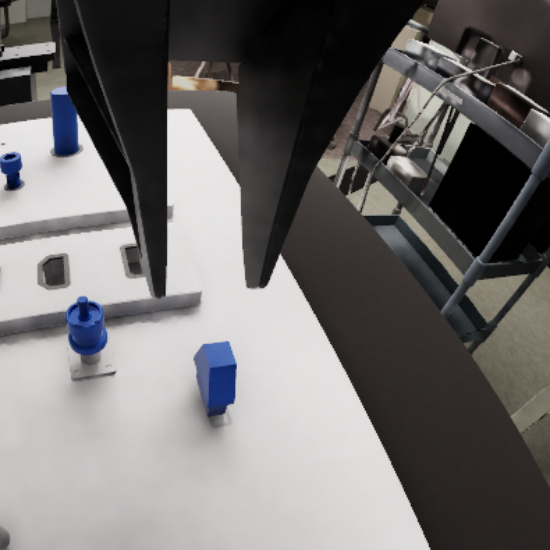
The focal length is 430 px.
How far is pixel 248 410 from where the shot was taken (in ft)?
0.500

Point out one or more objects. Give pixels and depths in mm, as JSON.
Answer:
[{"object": "cart", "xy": [437, 277], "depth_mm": 1508}, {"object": "small blue upright block", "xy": [210, 371], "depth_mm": 132}, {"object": "blue stepped cylinder", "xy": [85, 343], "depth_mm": 136}]

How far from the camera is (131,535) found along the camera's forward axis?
10.8 centimetres

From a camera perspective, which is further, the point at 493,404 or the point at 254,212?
the point at 493,404

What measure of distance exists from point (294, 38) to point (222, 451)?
129 mm

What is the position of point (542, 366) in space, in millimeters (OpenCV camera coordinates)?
(1188, 344, 1607)

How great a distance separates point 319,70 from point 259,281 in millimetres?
61

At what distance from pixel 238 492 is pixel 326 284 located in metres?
0.125

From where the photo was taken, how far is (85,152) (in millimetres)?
248

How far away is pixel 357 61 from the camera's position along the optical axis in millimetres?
88

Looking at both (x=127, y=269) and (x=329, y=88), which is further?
(x=127, y=269)

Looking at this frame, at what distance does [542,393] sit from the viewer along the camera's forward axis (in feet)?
3.544

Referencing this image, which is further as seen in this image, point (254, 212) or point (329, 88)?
point (254, 212)

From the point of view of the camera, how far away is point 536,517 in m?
0.152

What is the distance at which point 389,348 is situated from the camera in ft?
0.668

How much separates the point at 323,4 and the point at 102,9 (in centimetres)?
4.5

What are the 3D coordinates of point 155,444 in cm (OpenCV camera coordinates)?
(-4.1, 5.7, 13.3)

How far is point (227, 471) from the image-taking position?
5.22 inches
